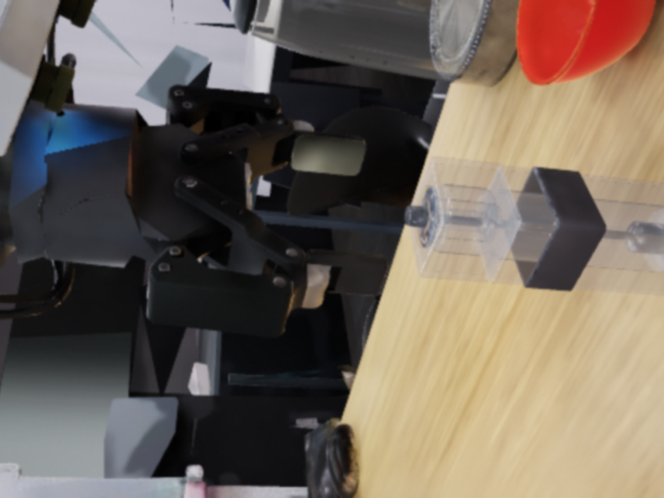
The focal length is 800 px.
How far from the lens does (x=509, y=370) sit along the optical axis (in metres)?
0.647

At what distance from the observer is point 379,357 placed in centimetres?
103.1

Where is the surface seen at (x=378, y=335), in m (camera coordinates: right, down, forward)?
(0.061, 0.113, 1.046)

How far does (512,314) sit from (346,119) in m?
0.706

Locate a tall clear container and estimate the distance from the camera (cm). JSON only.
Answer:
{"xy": [620, 237], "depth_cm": 39.5}

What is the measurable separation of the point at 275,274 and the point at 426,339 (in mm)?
540

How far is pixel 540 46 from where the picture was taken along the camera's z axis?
1.796 ft

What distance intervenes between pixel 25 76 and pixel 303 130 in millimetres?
176

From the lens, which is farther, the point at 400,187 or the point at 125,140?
the point at 400,187

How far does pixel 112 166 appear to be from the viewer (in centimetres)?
34.0

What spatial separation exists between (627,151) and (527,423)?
22.4 centimetres

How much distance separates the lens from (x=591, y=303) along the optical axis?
20.92 inches

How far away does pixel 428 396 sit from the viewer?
0.836 metres

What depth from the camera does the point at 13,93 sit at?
267 millimetres

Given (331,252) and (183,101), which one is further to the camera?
(183,101)

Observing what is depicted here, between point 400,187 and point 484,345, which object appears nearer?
point 484,345

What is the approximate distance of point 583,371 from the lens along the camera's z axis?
1.755 feet

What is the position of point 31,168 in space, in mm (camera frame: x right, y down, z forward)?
(-125, -33, 332)
